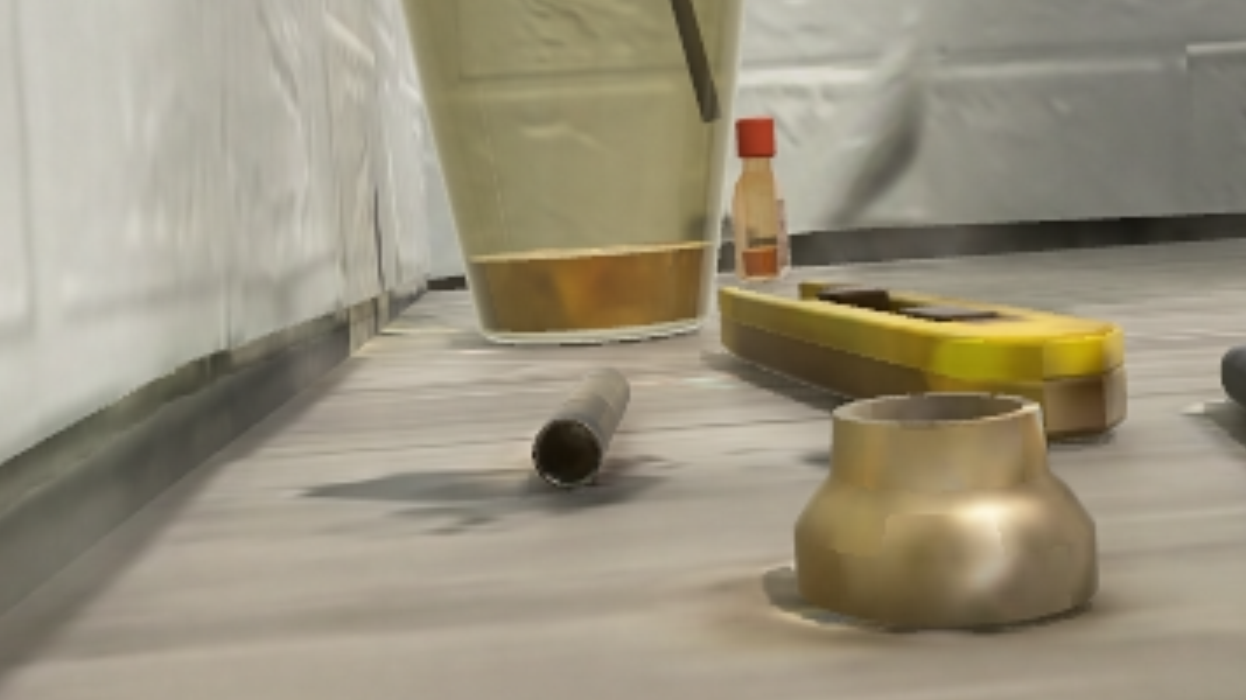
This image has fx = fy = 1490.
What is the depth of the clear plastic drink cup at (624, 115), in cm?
36.0
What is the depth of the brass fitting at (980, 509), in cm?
12.1
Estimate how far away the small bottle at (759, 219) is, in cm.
56.2
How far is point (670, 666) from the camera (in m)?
0.110
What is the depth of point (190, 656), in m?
0.121
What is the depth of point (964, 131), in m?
0.614
